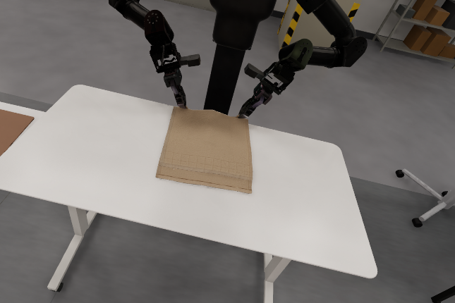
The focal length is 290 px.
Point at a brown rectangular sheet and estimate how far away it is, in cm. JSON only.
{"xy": [198, 135], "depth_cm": 111.7}
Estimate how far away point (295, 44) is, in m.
1.035
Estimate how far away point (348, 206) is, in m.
0.988
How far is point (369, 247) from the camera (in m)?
0.877
